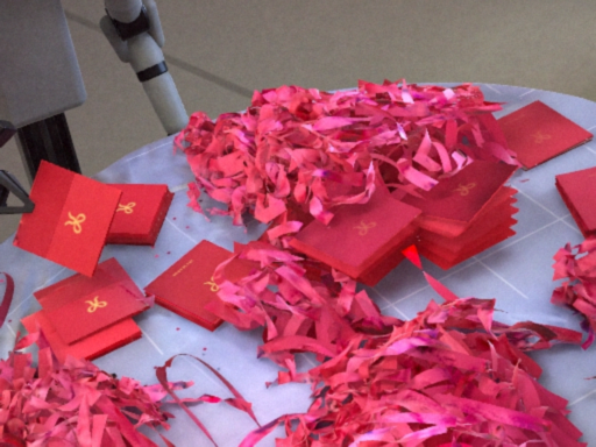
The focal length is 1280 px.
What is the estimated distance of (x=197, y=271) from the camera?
6.464ft

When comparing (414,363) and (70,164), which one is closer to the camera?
(414,363)

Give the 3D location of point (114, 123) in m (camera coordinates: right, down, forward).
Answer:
(-0.561, -0.305, 3.906)

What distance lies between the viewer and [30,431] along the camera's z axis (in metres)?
1.68

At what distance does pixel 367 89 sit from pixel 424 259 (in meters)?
0.29

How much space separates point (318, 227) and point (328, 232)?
0.02 meters

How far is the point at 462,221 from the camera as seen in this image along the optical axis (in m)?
1.84

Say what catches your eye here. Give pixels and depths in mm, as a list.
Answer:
- dark red ribbon (162, 369): 1835 mm
- flat red square packaging (64, 240): 1937 mm

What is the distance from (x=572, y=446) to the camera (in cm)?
161.9

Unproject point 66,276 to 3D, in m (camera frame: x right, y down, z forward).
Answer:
(-0.368, 0.084, 2.034)

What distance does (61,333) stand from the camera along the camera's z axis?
6.218ft

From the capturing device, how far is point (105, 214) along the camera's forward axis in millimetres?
1919

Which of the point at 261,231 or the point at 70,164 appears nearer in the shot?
the point at 261,231

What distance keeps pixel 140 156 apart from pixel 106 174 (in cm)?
7.1

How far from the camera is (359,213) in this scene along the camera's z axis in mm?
1903

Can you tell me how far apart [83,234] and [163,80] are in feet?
2.33

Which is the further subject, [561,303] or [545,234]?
[545,234]

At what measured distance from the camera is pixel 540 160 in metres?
2.10
